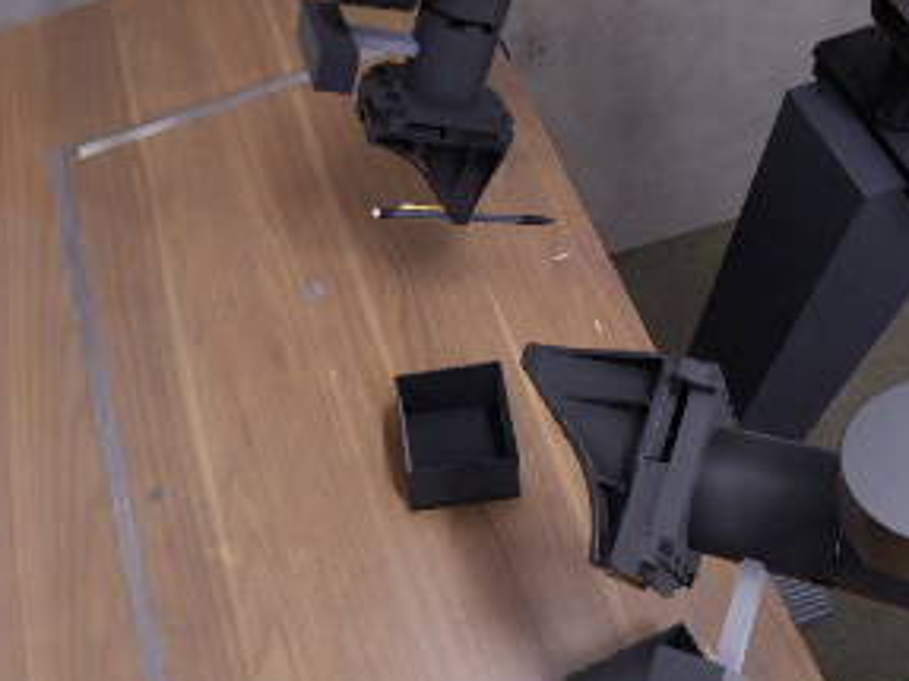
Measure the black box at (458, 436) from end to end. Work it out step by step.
Real span ≈ 10.7 cm
Edge pixels: (449, 367), (467, 502)
Span in the image = √((467 − 449)² + (502 − 367)²) = 136 px
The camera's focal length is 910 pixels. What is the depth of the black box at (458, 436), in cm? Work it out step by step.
Depth = focal length × real span ÷ span in the image = 910 × 10.7 ÷ 136 = 71.6 cm
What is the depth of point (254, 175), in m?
0.919
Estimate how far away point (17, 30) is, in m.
1.078
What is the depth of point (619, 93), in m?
1.439
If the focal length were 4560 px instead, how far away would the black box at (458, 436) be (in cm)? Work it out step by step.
Depth = focal length × real span ÷ span in the image = 4560 × 10.7 ÷ 136 = 358.8 cm
